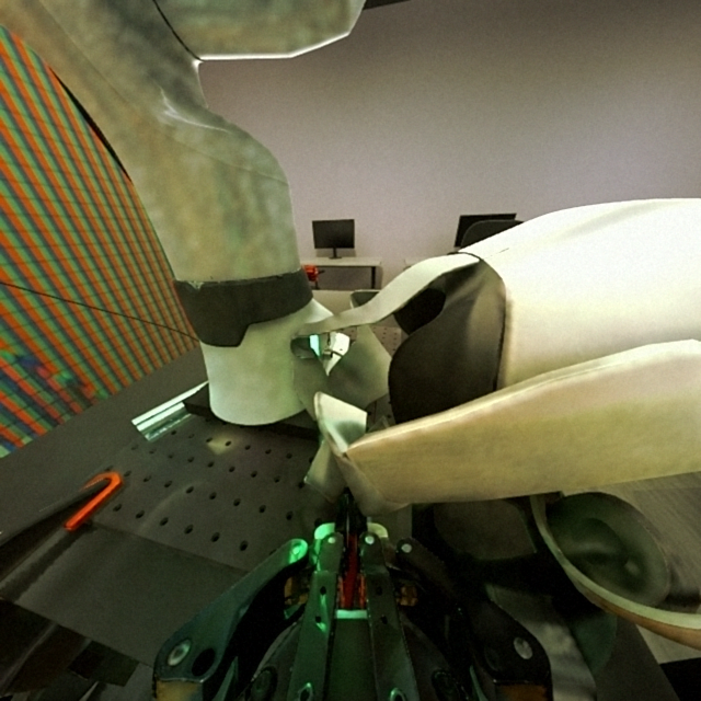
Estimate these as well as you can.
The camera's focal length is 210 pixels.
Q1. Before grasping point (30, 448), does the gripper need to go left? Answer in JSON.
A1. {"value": true}

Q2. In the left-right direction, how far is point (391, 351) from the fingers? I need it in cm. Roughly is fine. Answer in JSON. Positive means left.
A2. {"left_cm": -8}

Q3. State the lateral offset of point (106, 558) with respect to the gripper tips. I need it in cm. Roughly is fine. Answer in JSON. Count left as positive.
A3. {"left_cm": 19}

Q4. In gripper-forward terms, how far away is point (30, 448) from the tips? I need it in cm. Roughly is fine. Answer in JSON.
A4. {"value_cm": 10}

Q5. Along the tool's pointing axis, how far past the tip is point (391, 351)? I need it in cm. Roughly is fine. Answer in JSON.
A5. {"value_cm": 25}

